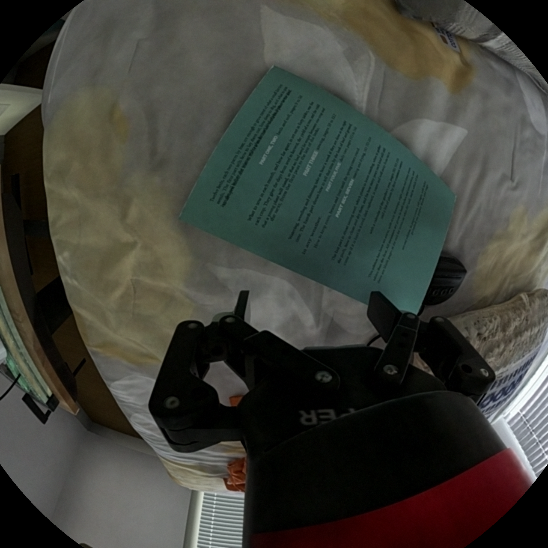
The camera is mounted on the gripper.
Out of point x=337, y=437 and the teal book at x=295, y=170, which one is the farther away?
the teal book at x=295, y=170
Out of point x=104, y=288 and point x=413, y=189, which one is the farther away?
point x=104, y=288
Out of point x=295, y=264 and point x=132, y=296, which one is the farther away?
point x=132, y=296
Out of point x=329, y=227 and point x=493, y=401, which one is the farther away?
point x=493, y=401
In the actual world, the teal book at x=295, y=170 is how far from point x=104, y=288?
25.2 cm
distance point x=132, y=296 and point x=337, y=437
28.6 cm
